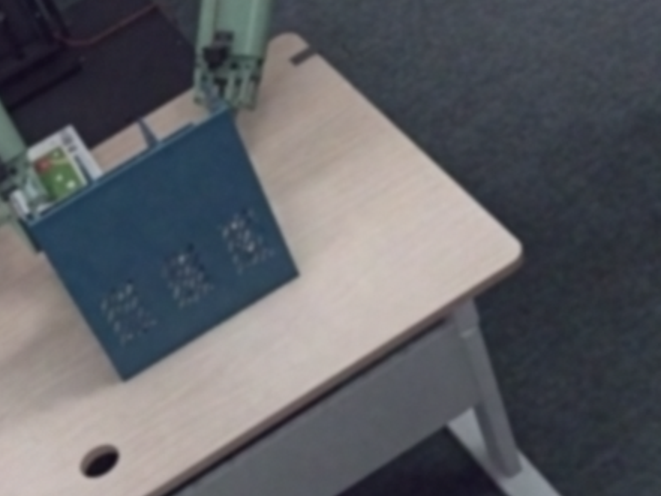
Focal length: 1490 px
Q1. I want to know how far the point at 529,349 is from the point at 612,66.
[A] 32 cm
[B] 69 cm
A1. [B] 69 cm

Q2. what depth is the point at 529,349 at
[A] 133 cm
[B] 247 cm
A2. [B] 247 cm

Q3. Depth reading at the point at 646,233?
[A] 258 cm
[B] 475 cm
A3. [A] 258 cm

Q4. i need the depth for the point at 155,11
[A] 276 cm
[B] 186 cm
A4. [A] 276 cm

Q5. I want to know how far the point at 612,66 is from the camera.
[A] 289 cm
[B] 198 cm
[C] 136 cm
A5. [A] 289 cm

